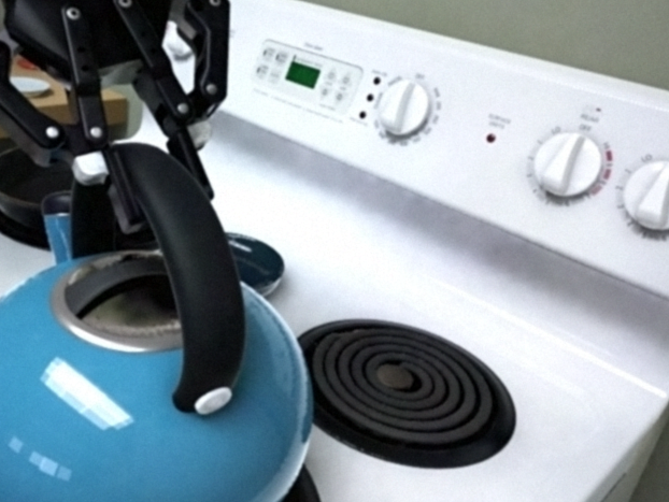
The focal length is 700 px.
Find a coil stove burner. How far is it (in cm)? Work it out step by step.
Location: (392, 399)
Edges: (313, 363), (490, 407)
Size in the image = √((490 - 313)² + (407 - 363)²) = 182 px
Actual size ≈ 14.1 cm
Distance from the camera = focal length × actual size / size in the image = 700 × 14.1 / 182 = 54.2 cm
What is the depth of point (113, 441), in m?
0.31
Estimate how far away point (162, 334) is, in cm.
35.8
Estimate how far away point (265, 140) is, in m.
0.86
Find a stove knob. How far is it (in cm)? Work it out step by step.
Location: (398, 100)
Edges: (392, 131), (416, 83)
Size in the image = √((416 - 392)² + (131 - 83)²) = 54 px
Actual size ≈ 5.0 cm
Distance from the camera = focal length × actual size / size in the image = 700 × 5.0 / 54 = 64.8 cm
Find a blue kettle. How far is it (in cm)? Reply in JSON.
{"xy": [51, 395], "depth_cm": 31.5}
